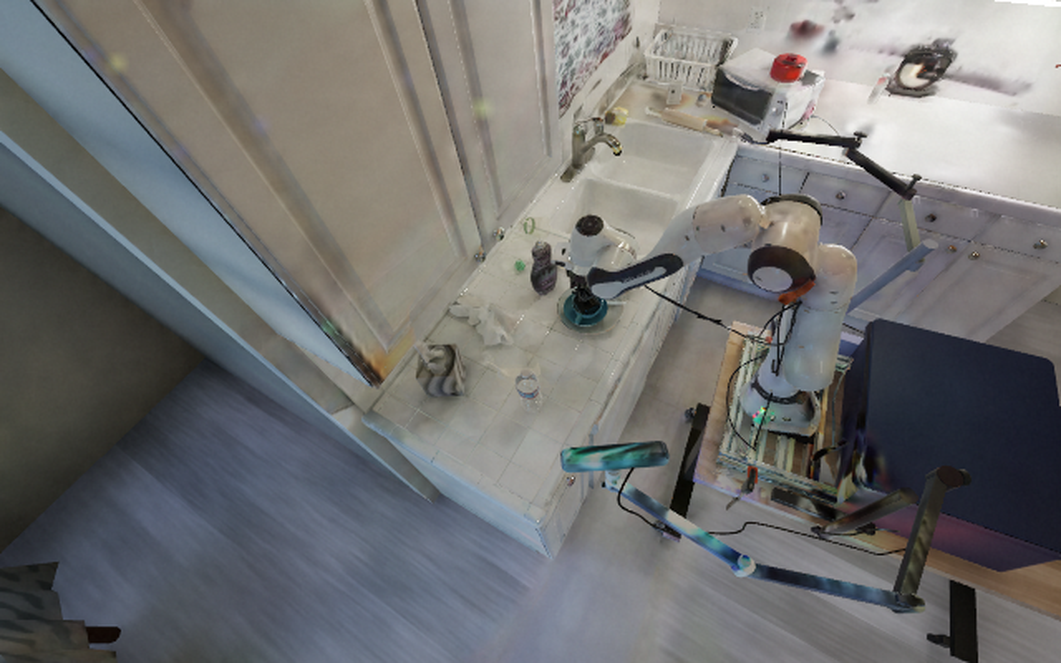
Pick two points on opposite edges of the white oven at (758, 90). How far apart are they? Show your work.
Actual span ≈ 42.6 cm
Opposite edges: (716, 72), (810, 112)
Apparent span = sqrt((810 - 716)^2 + (112 - 72)^2) = 102 px
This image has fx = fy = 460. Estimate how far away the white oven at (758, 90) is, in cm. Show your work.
Distance = focal length * actual span / apparent span = 460 * 42.6 / 102 = 192.1 cm
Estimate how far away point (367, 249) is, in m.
0.733
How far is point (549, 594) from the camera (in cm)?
189.4
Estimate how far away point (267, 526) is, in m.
2.166
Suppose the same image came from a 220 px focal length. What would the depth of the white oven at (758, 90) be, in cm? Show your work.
Distance = focal length * actual span / apparent span = 220 * 42.6 / 102 = 91.9 cm
